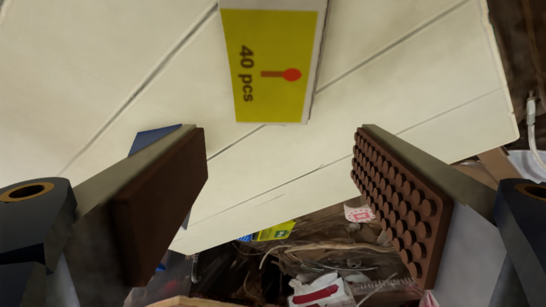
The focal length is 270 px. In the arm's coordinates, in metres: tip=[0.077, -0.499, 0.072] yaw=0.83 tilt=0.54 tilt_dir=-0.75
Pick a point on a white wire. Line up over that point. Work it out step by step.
White wire: pixel (532, 147)
Where the gripper would land: (278, 113)
Error right in the image ≈ 0.201 m
Error up in the image ≈ -0.085 m
Image right, in the arm's axes = (cos(yaw), sin(yaw)) = (cos(0.83), sin(0.83)) = (0.675, 0.738)
Image up, in the arm's axes = (-sin(yaw), cos(yaw)) = (-0.738, 0.675)
Move = error right × image right + error up × image up = 0.201 × (0.675, 0.738) + (-0.085) × (-0.738, 0.675) = (0.198, 0.091) m
New position = tip + move = (0.077, -0.499) + (0.198, 0.091) = (0.275, -0.408) m
Distance to move = √(0.198² + 0.091²) = 0.218 m
Lined up to begin with (within 0.02 m)? 0.218 ≥ 0.02, so no
